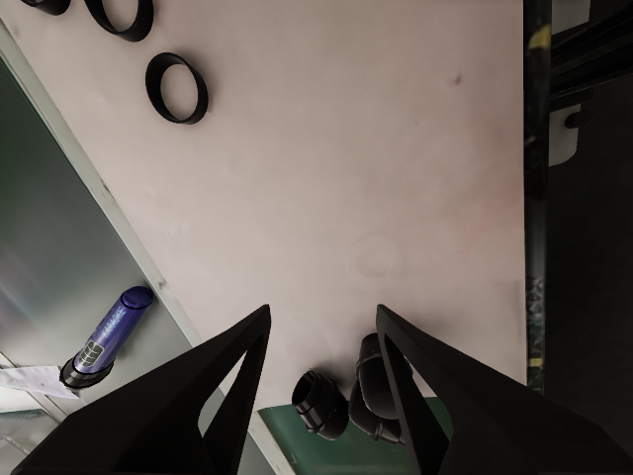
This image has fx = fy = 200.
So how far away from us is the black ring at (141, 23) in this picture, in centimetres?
13.6 centimetres.
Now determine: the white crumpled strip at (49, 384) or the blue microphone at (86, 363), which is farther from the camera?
The white crumpled strip.
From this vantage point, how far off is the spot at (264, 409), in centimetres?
28.5 centimetres.
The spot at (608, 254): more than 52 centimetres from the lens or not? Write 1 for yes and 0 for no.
1
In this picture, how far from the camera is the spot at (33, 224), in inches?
9.4 inches.
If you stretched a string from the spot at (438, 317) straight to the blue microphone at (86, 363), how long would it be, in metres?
0.422 metres.
